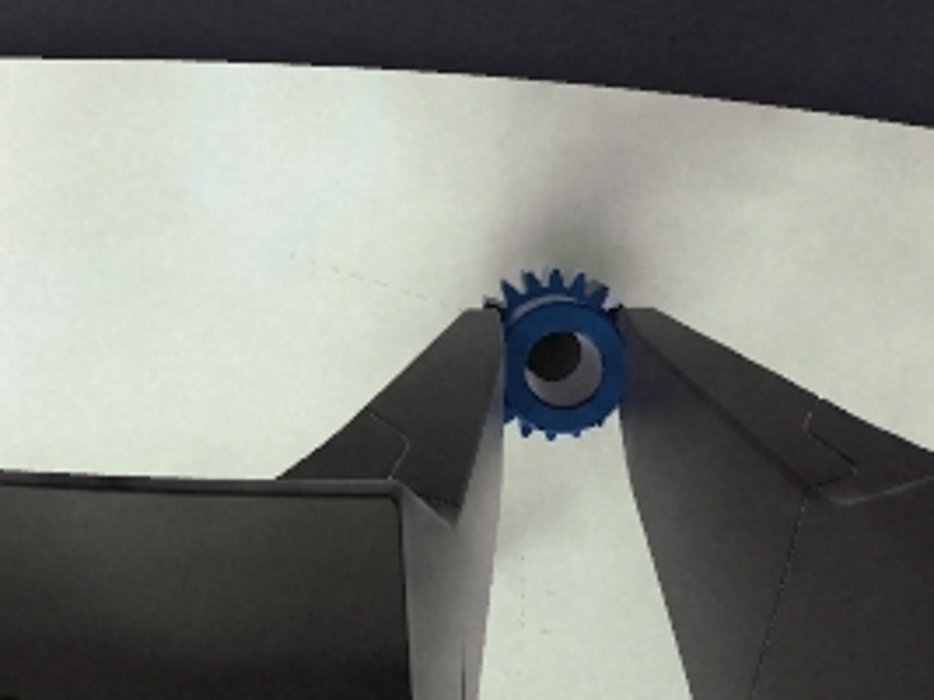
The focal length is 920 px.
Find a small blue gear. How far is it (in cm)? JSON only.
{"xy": [529, 393], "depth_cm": 10.6}
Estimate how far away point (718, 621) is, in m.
0.076
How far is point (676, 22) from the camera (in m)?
0.140
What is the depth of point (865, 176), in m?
0.135
